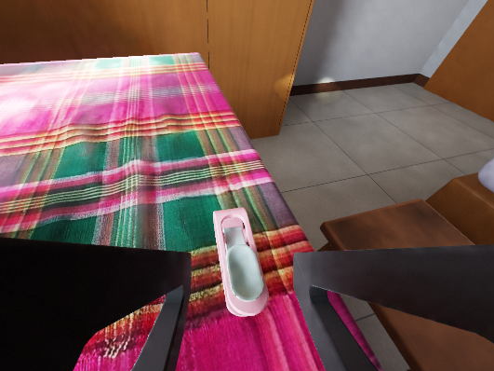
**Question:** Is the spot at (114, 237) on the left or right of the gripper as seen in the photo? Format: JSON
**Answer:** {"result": "left"}

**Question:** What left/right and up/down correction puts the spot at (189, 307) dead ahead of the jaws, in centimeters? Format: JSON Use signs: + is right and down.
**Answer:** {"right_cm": -2.4, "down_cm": 2.5}

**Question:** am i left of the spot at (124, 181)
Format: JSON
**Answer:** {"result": false}

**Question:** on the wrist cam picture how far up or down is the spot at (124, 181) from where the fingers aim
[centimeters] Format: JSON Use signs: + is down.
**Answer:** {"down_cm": -3.4}

